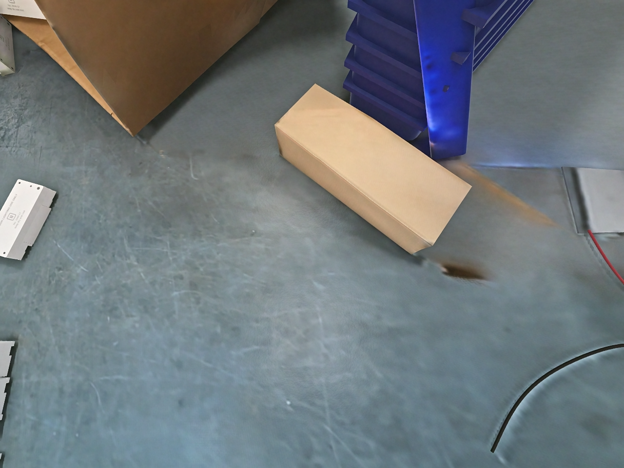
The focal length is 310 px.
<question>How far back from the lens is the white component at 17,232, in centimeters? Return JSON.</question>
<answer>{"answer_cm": 37.3}</answer>
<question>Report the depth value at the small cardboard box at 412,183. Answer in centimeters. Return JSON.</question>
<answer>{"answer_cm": 32.5}</answer>
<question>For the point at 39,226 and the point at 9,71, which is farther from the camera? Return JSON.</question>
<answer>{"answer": "point at 9,71"}</answer>
